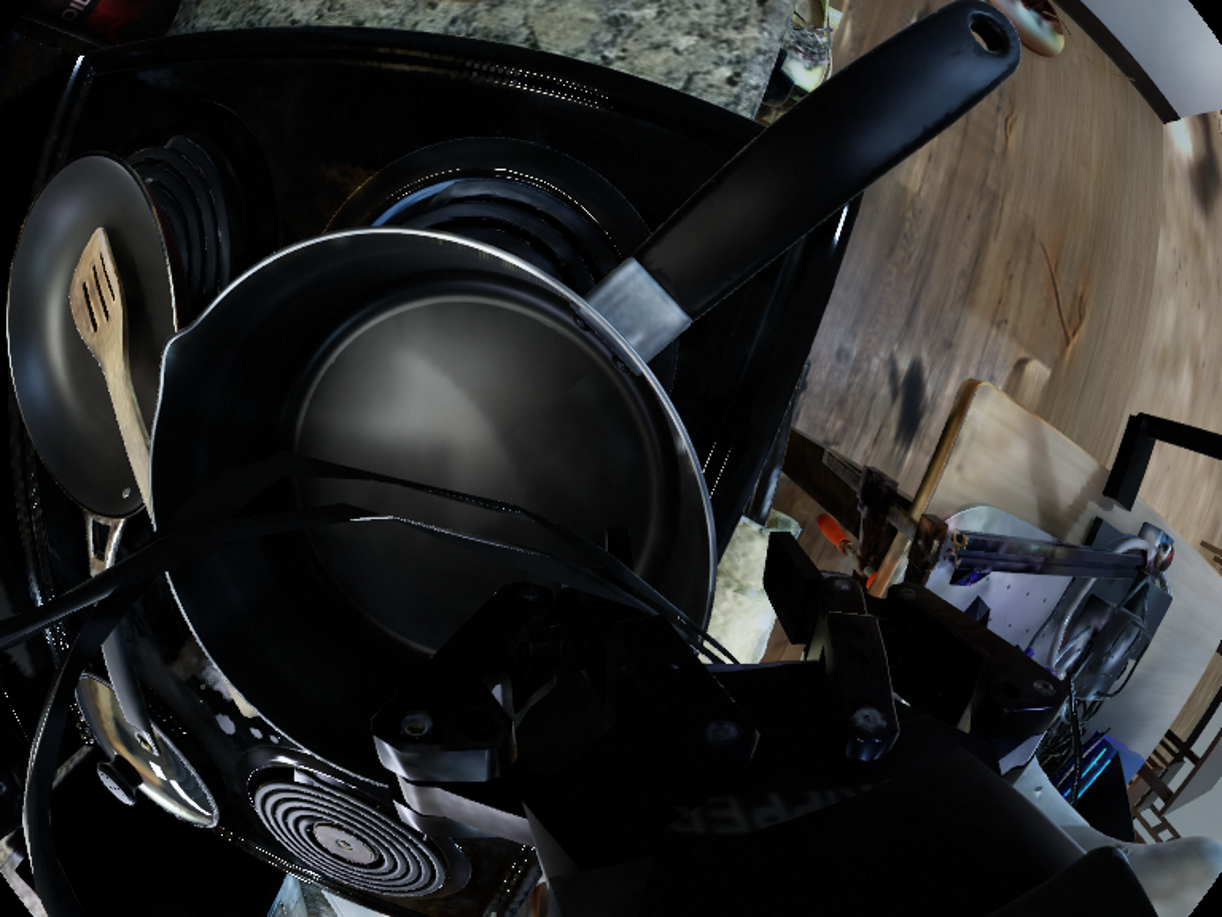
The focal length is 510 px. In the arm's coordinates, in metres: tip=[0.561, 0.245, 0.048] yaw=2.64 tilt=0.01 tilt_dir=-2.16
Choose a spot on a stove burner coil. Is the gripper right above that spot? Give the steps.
Stove burner coil: pixel (446, 214)
Spot straight below the gripper: (690, 541)
Gap right in the image ≈ -0.106 m
Gap up in the image ≈ 0.125 m
Image right, in the arm's axes = (cos(yaw), sin(yaw)) = (cos(2.64), sin(2.64)) = (-0.877, 0.481)
Image up, in the arm's axes = (-sin(yaw), cos(yaw)) = (-0.481, -0.877)
Move = gap right × image right + gap up × image up = -0.106 × (-0.877, 0.481) + 0.125 × (-0.481, -0.877) = (0.033, -0.161) m
Target = tip + move = (0.561, 0.245) + (0.033, -0.161) = (0.594, 0.084) m
Distance to move = √(0.033² + (-0.161)²) = 0.164 m
Lined up (within 0.02 m)? 0.164 ≥ 0.02, so no
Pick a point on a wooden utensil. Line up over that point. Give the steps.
Wooden utensil: pixel (108, 319)
Spot straight below the gripper: (690, 541)
Gap right in the image ≈ -0.319 m
Gap up in the image ≈ 0.094 m
Image right, in the arm's axes = (cos(yaw), sin(yaw)) = (cos(2.64), sin(2.64)) = (-0.877, 0.481)
Image up, in the arm's axes = (-sin(yaw), cos(yaw)) = (-0.481, -0.877)
Move = gap right × image right + gap up × image up = -0.319 × (-0.877, 0.481) + 0.094 × (-0.481, -0.877) = (0.235, -0.236) m
Target = tip + move = (0.561, 0.245) + (0.235, -0.236) = (0.796, 0.009) m
Distance to move = √(0.235² + (-0.236)²) = 0.333 m
Lined up before moving (within 0.02 m)? 0.333 ≥ 0.02, so no
